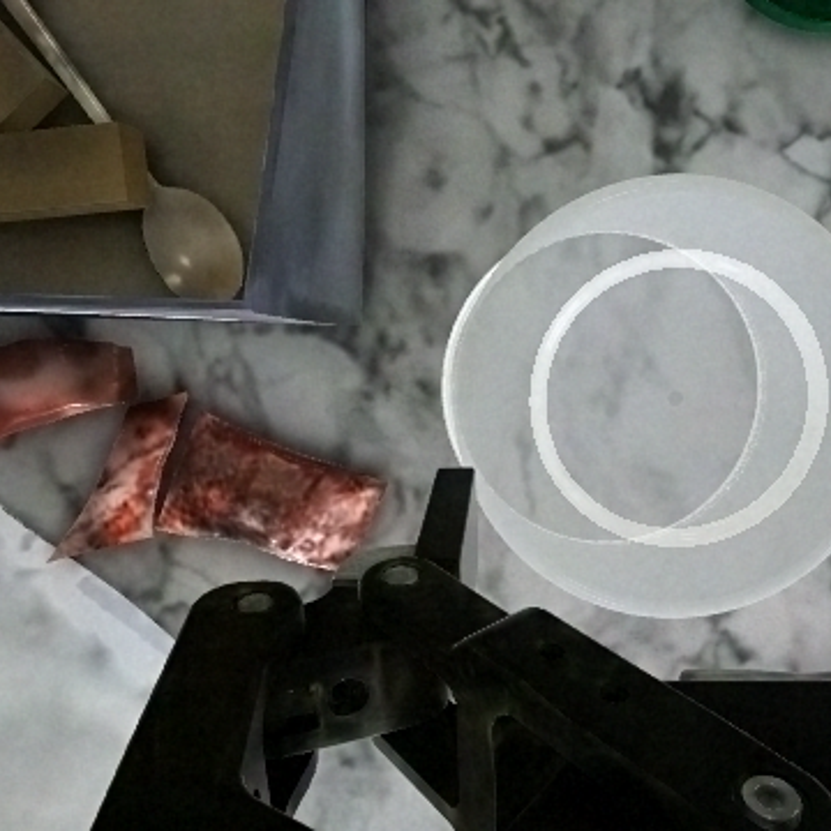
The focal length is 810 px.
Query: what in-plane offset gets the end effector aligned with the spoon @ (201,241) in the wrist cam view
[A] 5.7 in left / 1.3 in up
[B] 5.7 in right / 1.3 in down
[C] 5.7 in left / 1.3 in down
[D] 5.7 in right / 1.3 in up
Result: A
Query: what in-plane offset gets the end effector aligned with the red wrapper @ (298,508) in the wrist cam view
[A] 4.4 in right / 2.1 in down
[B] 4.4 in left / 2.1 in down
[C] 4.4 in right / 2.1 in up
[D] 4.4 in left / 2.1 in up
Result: B
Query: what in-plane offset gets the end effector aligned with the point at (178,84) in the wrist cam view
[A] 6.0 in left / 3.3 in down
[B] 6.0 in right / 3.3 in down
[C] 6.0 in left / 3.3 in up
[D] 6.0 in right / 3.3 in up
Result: C
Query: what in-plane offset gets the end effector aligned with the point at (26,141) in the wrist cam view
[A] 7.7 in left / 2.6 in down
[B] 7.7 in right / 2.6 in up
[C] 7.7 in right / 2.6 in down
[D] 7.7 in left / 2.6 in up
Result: D
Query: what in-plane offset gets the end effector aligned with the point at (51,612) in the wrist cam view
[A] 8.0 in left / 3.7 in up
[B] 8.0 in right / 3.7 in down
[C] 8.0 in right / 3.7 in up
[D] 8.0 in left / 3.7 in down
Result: D
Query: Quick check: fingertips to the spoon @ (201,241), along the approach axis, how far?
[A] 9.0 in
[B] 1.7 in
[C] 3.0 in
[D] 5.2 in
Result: D
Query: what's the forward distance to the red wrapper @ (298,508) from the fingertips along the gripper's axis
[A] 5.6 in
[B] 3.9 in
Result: B
